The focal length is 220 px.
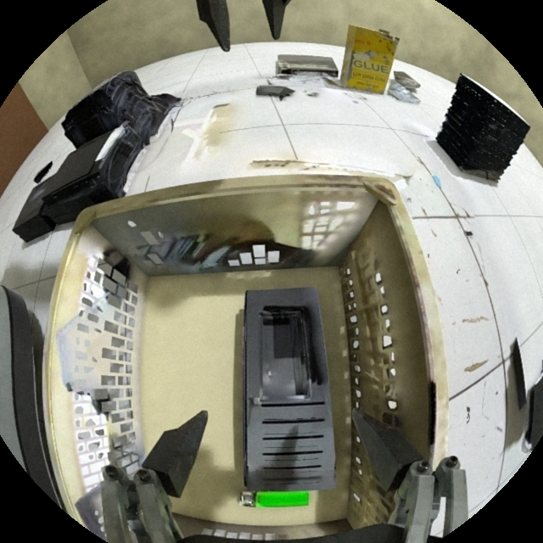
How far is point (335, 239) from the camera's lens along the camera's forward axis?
230 mm

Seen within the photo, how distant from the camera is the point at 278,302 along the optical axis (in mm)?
215

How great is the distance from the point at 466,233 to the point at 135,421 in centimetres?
62.4

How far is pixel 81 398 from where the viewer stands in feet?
0.42

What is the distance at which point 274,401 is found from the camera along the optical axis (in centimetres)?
18.1

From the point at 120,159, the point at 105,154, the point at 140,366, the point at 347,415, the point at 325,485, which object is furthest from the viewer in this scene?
the point at 120,159

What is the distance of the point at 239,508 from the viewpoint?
15.5 centimetres

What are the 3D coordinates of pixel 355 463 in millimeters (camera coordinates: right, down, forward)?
(97, 223, 171)

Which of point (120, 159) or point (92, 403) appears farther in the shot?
point (120, 159)

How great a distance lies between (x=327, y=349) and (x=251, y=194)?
18.8 centimetres

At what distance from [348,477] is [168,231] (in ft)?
1.17

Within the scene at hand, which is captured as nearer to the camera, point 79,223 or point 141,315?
point 79,223

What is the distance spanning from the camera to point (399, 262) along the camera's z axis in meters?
0.15

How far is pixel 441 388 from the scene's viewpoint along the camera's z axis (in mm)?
96

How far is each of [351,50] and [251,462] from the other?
3.275ft

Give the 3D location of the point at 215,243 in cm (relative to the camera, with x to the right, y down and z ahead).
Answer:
(-5.9, -3.0, 22.6)

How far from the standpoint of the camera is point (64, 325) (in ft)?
0.43

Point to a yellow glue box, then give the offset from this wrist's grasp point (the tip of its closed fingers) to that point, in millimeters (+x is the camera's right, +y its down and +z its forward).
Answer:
(365, 52), offset (302, -805, 288)
